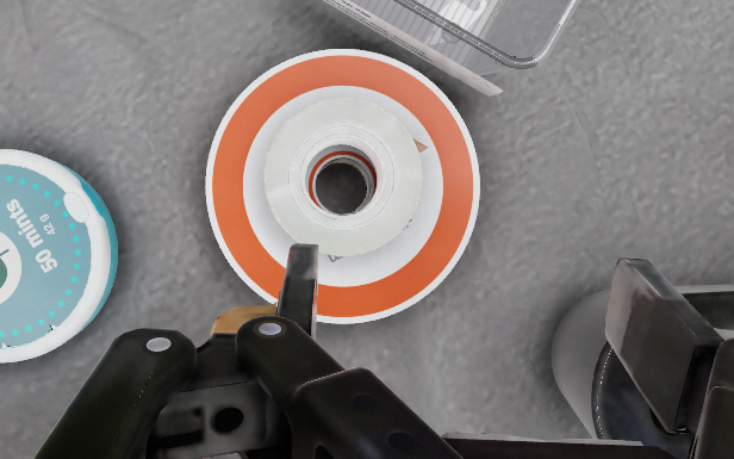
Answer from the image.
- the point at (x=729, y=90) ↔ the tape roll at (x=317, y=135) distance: 17.5 cm
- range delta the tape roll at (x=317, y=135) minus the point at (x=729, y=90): -5.6 cm
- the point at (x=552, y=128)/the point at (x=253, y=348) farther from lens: the point at (x=552, y=128)
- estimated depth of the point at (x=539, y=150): 27.6 cm
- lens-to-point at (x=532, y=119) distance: 27.5 cm
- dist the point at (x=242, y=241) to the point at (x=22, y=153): 8.7 cm
